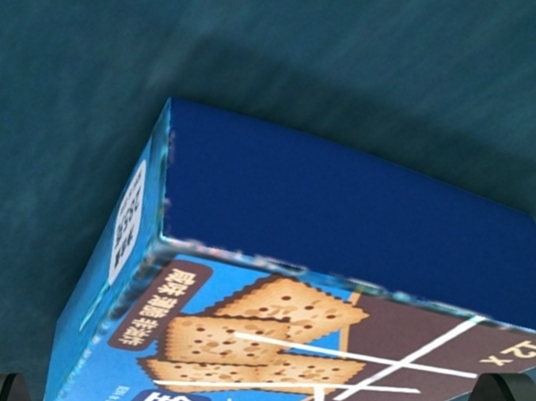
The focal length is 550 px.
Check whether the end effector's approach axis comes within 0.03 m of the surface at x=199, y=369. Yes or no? no
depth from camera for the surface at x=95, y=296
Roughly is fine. approx. 0.19 m
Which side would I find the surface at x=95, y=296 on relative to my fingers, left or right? left
